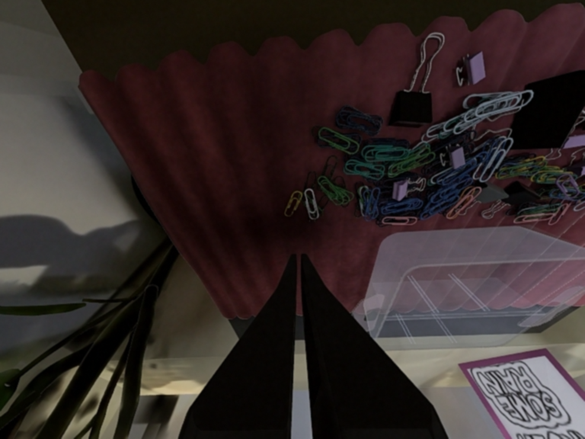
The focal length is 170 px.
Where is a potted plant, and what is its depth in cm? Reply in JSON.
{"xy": [130, 359], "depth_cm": 22.5}
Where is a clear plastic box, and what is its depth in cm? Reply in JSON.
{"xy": [465, 293], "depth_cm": 17.5}
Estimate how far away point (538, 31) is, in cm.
9.3
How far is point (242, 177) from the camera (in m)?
0.137
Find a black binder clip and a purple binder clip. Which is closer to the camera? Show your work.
Black binder clip: at (404, 116), depth ≈ 10.2 cm
Purple binder clip: at (398, 195), depth ≈ 12.8 cm
Compare the depths: 10.2 < 12.8
Closer to the camera: black binder clip
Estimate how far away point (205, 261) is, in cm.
19.2
